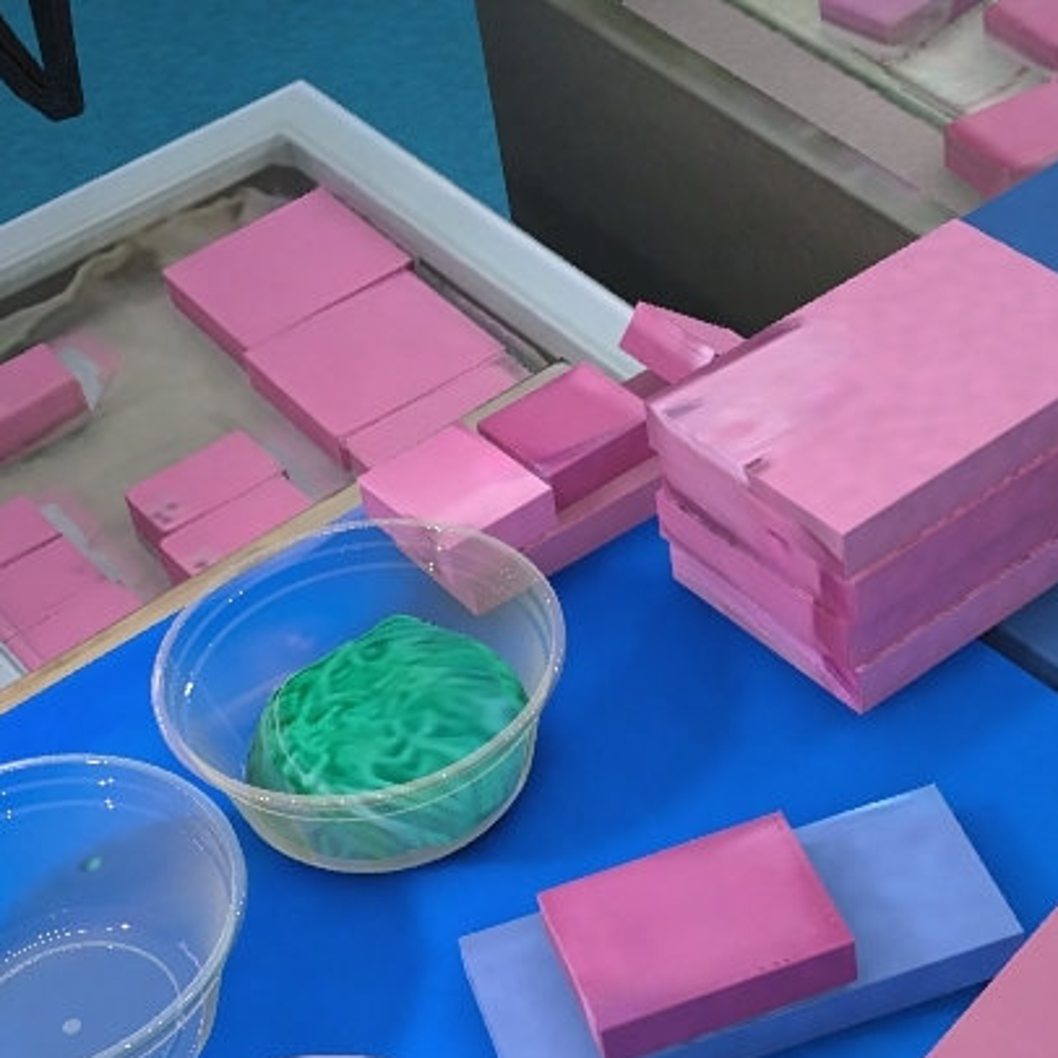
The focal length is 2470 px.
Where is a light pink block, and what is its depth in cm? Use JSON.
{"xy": [975, 363], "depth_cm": 85.3}
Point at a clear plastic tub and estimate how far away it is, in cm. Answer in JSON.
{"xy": [19, 1004], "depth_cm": 80.3}
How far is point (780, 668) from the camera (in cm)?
87.9
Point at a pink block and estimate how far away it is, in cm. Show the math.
Location: (783, 939)
Edge pixels: (568, 982), (825, 891)
Apparent span = √((825 − 568)² + (982 − 891)²) = 273 px
Actual span ≈ 8.4 cm
Depth = focal length × actual span ÷ apparent span = 2470 × 8.4 ÷ 273 = 76.0 cm
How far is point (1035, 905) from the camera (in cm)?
79.3
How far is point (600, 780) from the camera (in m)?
0.85
